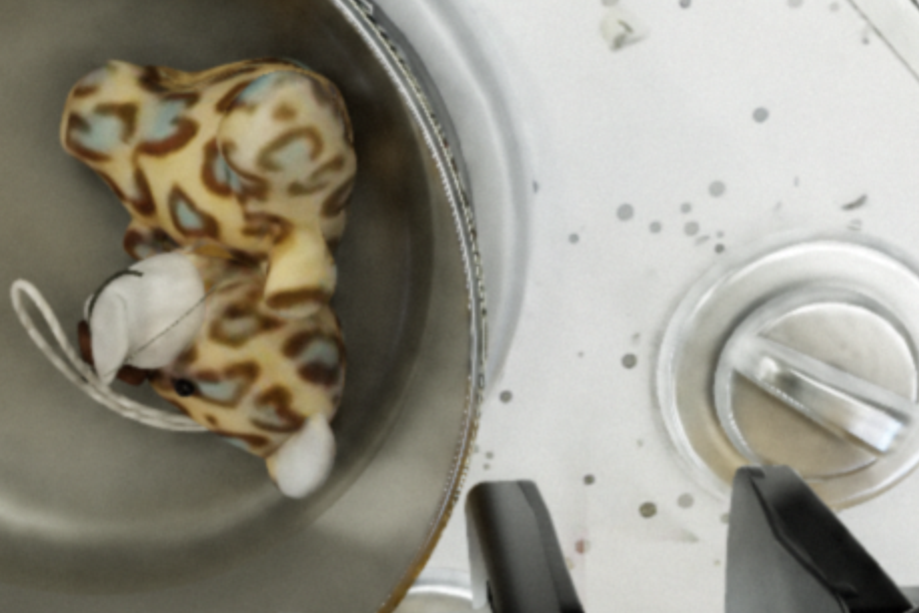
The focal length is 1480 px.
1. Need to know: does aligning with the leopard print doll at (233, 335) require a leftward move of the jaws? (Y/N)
Y.
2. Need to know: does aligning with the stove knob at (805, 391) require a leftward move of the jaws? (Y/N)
N.
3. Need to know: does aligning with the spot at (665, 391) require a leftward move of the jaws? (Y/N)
N.
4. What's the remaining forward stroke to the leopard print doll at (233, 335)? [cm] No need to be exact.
About 5 centimeters.
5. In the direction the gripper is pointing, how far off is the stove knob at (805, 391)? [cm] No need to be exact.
About 8 centimeters.
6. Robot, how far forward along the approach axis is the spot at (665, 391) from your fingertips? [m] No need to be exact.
About 0.10 meters.
